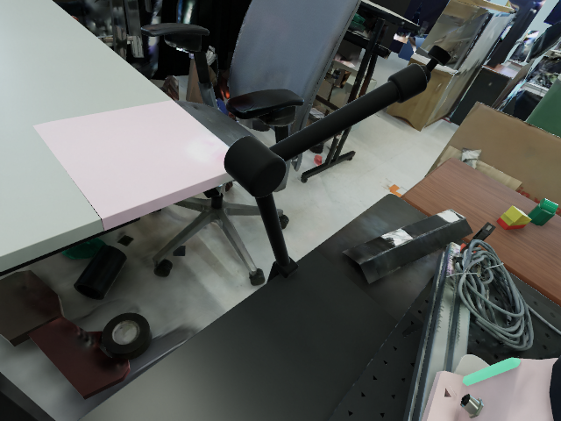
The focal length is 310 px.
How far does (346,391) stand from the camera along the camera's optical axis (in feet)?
1.142

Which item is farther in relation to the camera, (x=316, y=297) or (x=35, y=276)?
(x=35, y=276)

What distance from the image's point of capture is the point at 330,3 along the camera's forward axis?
91.4cm

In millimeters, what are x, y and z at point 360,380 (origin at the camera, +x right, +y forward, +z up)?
(90, 348, -190)

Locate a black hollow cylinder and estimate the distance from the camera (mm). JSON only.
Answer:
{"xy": [95, 288], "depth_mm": 1108}

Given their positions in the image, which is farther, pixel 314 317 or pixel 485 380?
pixel 314 317

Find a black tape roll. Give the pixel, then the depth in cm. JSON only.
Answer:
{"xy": [131, 333], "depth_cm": 106.9}

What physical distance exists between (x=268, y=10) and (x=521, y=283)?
108.9cm

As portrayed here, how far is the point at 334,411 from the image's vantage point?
0.323 metres

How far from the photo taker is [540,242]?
715 mm

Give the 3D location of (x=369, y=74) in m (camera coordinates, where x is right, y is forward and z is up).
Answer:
(0.485, 1.694, 0.739)

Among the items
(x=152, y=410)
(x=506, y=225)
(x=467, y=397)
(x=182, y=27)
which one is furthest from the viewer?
(x=182, y=27)

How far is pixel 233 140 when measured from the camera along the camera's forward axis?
1.122m

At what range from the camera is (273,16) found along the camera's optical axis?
1.079 metres

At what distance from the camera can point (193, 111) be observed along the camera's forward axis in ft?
3.875

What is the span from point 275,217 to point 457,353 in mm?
258

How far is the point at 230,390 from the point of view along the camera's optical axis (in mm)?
325

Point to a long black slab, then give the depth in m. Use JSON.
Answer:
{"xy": [451, 228], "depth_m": 0.583}

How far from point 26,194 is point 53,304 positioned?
87.1 centimetres
